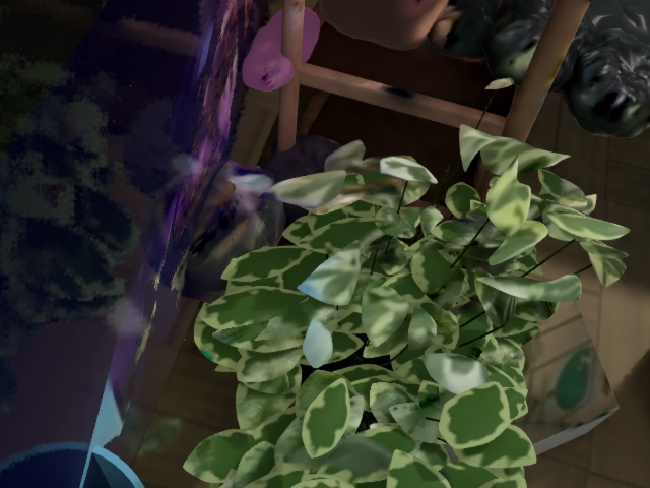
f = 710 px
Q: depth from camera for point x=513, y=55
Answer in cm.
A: Roughly 53.9 centimetres.
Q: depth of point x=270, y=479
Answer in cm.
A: 43.8 centimetres from the camera.
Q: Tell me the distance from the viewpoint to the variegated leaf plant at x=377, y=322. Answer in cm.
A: 45.1 centimetres or so.
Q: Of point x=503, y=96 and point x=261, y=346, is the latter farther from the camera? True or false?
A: False
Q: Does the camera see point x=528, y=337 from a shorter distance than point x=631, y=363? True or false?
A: True
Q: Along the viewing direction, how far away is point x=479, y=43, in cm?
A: It's 57.2 centimetres away.
